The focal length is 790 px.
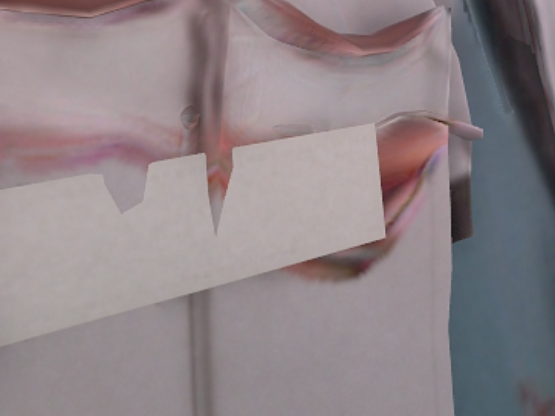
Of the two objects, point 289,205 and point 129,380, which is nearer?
point 129,380

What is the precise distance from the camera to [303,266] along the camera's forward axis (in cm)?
24.0

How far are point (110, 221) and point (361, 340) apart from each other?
0.096 m

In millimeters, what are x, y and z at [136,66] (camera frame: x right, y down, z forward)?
(-34, -35, 199)

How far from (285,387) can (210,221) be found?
5.9 cm

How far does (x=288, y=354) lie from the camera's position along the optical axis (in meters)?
0.236

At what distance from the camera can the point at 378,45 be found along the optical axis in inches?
10.18

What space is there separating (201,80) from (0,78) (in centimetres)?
4.9

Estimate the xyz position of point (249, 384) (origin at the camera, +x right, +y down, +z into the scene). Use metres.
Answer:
(-0.008, 0.051, 0.227)

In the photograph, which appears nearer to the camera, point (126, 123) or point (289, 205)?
point (126, 123)

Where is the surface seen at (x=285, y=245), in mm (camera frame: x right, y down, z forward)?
(2, 11, 225)

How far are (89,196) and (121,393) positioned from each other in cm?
5.2

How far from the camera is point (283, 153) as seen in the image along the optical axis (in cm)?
22.3

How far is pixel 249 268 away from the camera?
0.718 ft

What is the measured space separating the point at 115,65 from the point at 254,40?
0.135ft

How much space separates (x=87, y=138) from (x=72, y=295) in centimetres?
3.8

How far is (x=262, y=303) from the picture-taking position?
0.229m

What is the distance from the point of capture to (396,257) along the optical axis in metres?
0.263

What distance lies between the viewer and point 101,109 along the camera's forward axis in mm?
195

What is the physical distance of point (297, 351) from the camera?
23.8cm
